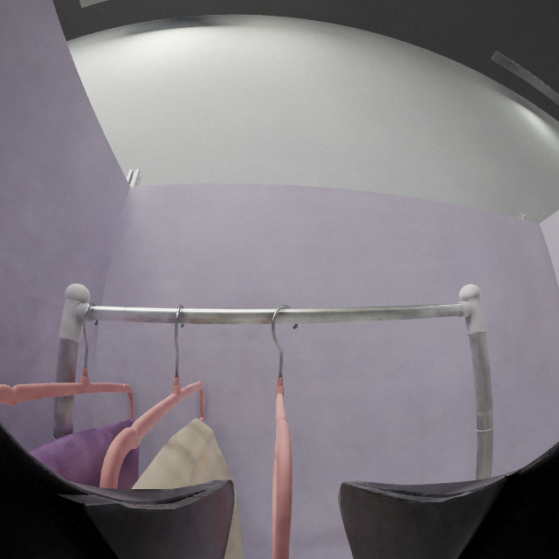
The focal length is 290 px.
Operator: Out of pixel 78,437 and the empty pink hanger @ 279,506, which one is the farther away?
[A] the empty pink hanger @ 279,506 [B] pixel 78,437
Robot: B
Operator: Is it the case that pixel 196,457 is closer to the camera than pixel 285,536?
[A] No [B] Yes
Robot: A
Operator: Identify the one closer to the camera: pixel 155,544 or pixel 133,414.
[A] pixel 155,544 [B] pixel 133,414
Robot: A
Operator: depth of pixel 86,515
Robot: 1.5 centimeters
